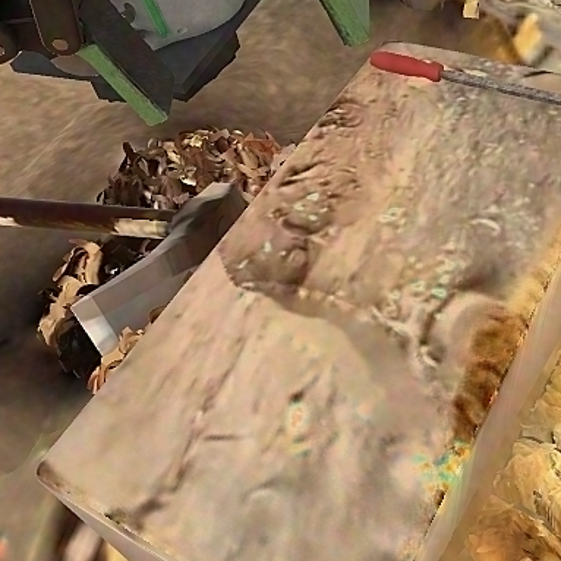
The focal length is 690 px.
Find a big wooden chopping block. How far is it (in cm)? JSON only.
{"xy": [333, 441], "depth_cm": 37.1}
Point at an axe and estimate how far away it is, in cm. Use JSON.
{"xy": [155, 277], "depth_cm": 57.4}
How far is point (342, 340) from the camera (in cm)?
41.4
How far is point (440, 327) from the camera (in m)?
0.410
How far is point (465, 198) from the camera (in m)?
0.477
